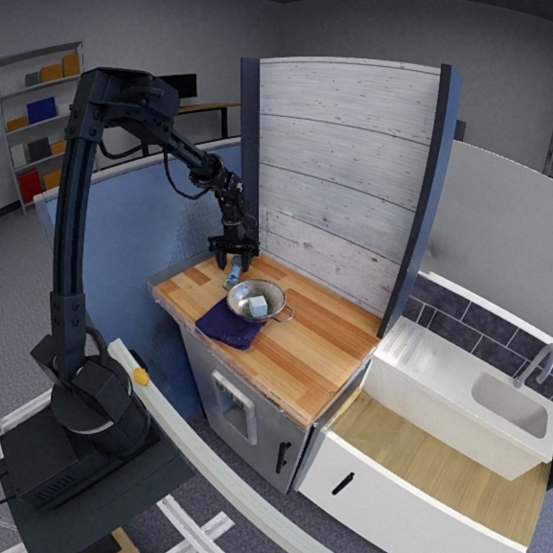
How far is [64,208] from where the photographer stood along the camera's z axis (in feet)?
0.61

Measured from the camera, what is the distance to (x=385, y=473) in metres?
0.38

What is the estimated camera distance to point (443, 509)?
31.1 centimetres

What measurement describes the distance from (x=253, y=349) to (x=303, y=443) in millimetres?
181

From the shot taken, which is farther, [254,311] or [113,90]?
[254,311]

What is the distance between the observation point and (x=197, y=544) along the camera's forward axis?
21.1 cm

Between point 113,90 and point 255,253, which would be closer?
point 113,90

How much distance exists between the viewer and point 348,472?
44.9cm

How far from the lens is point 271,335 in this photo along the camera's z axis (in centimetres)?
46.6

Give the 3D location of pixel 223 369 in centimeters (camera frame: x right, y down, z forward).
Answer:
(-9.4, 16.7, 50.7)

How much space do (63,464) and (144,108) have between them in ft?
1.13

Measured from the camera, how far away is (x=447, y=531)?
318mm

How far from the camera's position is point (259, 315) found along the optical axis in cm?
47.7

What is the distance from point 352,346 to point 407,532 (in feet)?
1.48

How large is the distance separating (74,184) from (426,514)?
0.65 meters

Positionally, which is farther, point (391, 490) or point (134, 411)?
point (391, 490)

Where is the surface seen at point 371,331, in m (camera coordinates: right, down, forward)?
(0.162, 0.093, 0.479)
